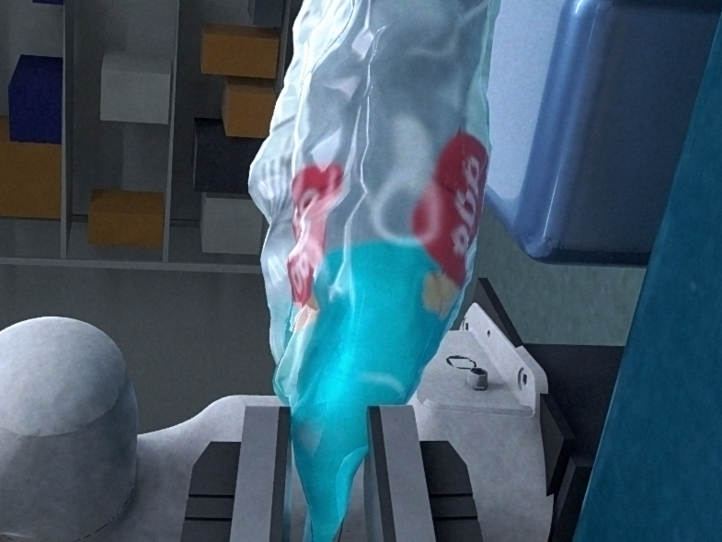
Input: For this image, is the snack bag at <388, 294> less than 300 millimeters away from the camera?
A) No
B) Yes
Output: B)
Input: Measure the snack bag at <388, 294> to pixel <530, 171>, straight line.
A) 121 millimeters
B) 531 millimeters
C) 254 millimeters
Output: B)
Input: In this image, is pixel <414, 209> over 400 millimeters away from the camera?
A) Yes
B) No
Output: B)
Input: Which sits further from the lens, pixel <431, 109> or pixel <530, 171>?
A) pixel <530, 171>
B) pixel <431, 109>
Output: A)
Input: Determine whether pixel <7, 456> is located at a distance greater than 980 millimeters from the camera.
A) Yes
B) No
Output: B)
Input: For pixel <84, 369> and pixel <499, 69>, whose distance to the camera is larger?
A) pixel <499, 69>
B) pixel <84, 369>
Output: A)
